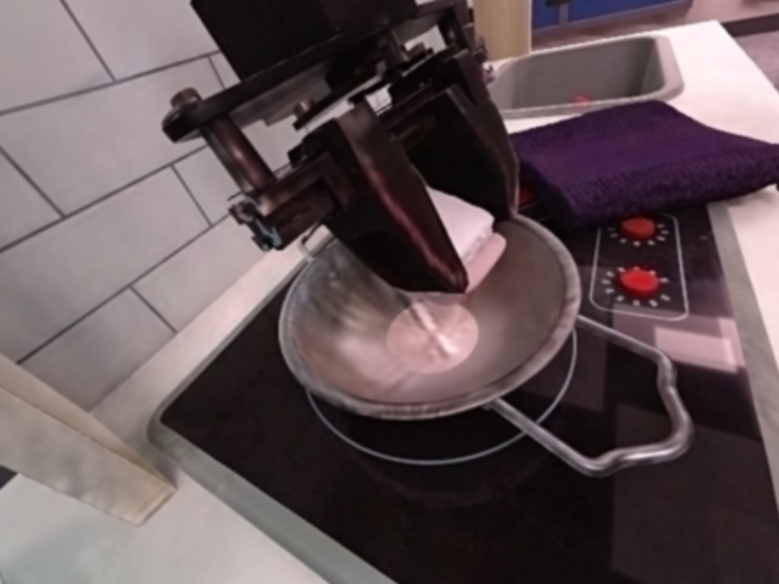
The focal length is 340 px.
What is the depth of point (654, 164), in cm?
15.6
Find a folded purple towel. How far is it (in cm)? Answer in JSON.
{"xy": [634, 160], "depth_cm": 16.3}
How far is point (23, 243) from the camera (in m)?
0.128
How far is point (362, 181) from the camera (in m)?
0.072
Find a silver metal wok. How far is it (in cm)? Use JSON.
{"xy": [485, 337], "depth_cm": 12.6}
